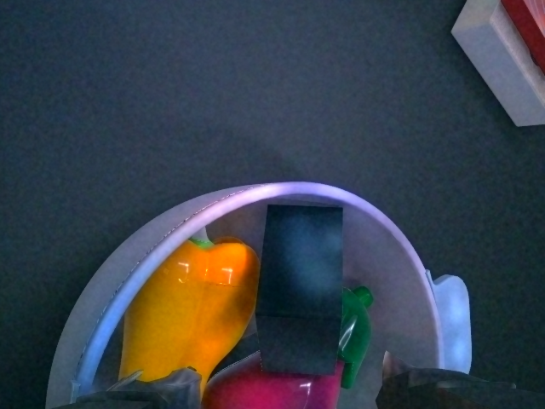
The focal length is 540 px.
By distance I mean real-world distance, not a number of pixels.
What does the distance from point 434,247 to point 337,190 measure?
4.96 inches

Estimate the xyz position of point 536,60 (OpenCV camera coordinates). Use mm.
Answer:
(124, -67, 254)

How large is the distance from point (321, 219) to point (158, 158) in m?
0.06

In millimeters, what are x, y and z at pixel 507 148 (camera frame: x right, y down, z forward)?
(125, -30, 288)

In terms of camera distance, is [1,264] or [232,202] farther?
[1,264]

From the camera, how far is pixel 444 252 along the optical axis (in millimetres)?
261

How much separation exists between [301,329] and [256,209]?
0.151 ft

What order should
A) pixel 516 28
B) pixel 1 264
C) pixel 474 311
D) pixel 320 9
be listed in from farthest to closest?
pixel 474 311, pixel 516 28, pixel 320 9, pixel 1 264

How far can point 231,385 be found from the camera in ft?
0.53

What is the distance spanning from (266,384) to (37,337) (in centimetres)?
6.8

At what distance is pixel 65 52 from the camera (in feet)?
0.52

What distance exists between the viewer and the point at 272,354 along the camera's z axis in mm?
152

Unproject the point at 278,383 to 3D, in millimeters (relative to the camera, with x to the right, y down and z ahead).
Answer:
(2, 53, 160)

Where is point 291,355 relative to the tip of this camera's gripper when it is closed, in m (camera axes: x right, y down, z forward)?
(0.002, 0.005, 0.041)

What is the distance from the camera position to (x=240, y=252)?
14.9cm

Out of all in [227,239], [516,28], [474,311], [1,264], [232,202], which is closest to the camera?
[232,202]

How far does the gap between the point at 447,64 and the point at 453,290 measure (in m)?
0.12

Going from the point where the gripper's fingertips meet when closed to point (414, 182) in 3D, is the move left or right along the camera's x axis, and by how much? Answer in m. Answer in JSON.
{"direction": "right", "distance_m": 0.061}

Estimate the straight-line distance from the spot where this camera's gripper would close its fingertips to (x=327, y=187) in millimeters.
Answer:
55

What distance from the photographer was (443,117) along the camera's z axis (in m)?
0.26

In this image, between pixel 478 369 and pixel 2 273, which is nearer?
pixel 2 273

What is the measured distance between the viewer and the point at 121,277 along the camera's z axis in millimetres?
119

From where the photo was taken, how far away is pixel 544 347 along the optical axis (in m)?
0.32

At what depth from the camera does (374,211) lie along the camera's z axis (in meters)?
0.16

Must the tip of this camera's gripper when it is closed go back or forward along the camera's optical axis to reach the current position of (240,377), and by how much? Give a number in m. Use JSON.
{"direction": "forward", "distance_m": 0.053}

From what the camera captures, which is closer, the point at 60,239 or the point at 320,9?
the point at 60,239

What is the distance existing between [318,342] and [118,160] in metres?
0.08
